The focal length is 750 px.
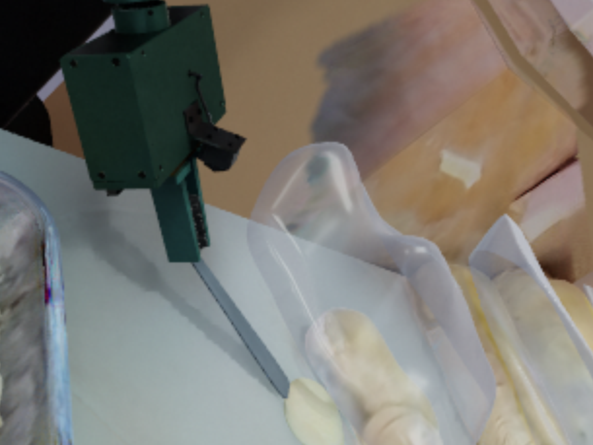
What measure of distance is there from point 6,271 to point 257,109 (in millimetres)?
485

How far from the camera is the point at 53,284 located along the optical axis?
47.9cm

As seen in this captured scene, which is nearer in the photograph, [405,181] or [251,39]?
[405,181]

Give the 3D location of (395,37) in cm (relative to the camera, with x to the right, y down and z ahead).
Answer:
(10.9, -20.1, 80.4)

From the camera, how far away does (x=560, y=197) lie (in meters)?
0.923

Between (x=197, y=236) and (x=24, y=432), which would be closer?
(x=24, y=432)

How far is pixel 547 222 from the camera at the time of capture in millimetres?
971

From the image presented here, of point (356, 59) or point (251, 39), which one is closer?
point (356, 59)

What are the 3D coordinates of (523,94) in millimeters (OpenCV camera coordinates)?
(229, -129, 728)

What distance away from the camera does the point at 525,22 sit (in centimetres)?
68.2

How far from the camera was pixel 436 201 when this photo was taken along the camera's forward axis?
855 mm

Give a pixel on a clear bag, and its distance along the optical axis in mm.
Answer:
(331, 300), 715 mm

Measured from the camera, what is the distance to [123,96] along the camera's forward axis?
471 millimetres

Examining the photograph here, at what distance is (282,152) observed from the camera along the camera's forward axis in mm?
885

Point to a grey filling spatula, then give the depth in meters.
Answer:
(222, 296), 0.621 meters

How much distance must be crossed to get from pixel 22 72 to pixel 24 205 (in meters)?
0.388

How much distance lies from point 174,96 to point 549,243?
0.679 m

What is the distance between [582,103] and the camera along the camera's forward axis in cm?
75.7

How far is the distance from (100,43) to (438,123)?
1.175 ft
